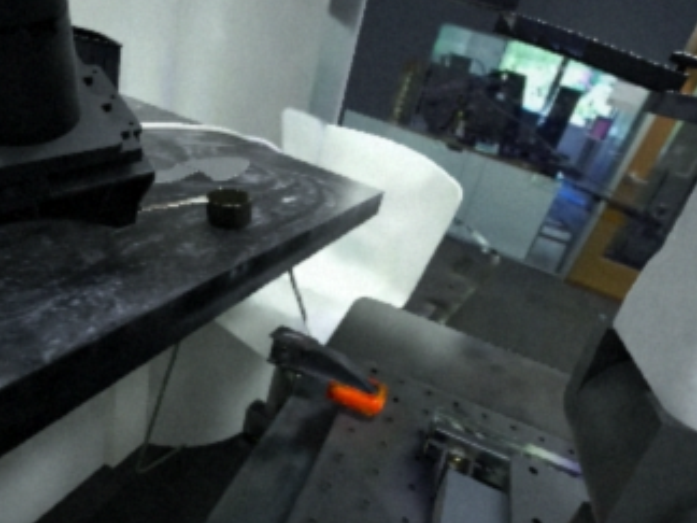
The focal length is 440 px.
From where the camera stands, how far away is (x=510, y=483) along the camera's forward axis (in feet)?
0.845

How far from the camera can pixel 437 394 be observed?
14.66 inches

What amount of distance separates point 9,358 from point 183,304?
0.319 feet

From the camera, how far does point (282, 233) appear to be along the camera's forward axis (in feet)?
1.344

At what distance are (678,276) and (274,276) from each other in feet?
1.044

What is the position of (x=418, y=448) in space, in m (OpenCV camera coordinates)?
(0.051, 0.138, 0.310)

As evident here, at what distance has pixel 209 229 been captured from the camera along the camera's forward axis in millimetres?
376

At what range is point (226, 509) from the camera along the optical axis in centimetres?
24.9

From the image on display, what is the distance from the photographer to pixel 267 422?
0.363m

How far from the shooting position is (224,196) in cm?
40.2

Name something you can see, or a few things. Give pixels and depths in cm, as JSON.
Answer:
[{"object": "grey serving utensil", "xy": [231, 166], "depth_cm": 55.0}]

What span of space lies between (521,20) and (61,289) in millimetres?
626

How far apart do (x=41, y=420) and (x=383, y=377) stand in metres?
0.245

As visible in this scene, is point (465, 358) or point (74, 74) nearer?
point (74, 74)

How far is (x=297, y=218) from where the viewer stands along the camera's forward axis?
1.496 feet

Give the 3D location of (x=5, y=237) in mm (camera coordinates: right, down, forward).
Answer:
(-219, -14, 285)

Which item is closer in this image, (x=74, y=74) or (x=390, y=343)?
(x=74, y=74)

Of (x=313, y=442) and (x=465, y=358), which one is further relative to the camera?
(x=465, y=358)
